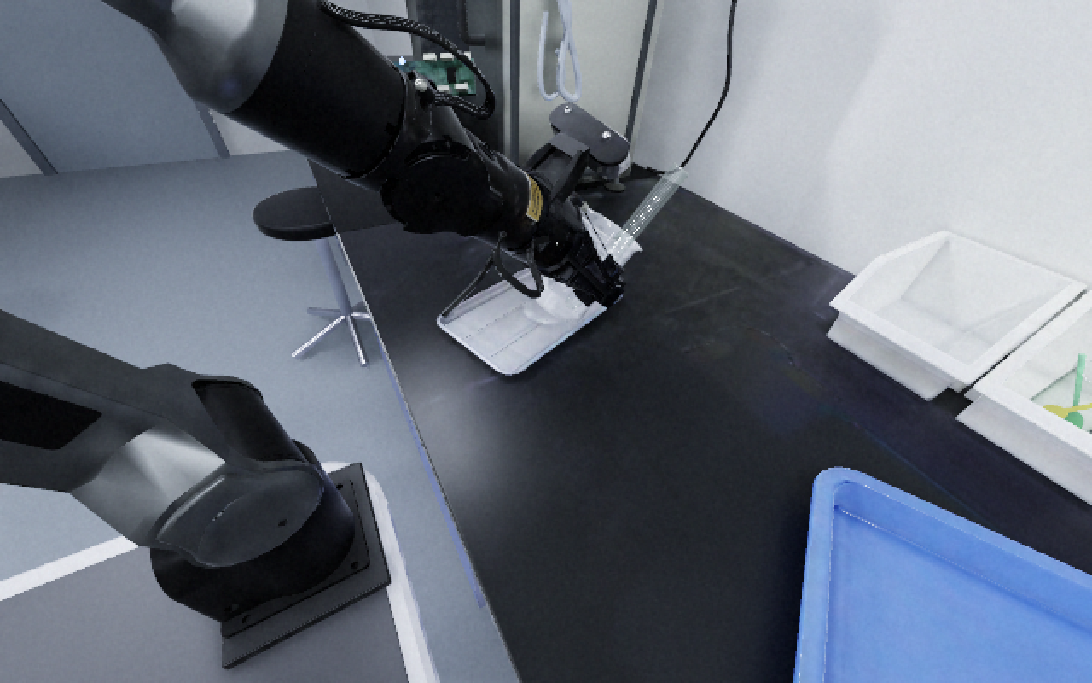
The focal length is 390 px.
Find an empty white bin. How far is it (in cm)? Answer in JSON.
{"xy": [963, 301], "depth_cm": 57.1}
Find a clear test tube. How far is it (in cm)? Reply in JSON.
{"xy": [654, 202], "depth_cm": 37.6}
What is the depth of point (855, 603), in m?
0.31
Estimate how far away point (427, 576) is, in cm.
100.1
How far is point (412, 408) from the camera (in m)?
0.43
